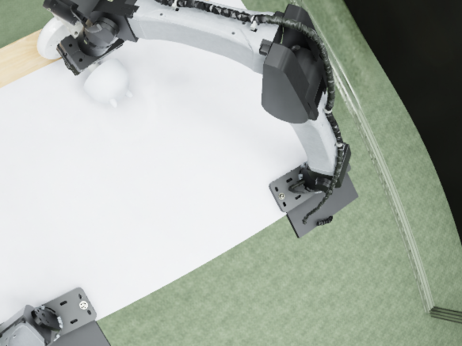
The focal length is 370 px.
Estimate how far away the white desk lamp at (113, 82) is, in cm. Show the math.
Real size ≈ 8.8 cm
Opposite edges: (84, 91), (129, 78)
Size in pixels = √((129 − 84)² + (91 − 78)²) = 47 px
Distance from the camera = focal length × real size ÷ size in pixels = 370 × 8.8 ÷ 47 = 69.3 cm
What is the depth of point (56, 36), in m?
0.659
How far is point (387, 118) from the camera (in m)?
1.502
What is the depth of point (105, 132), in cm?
71.5
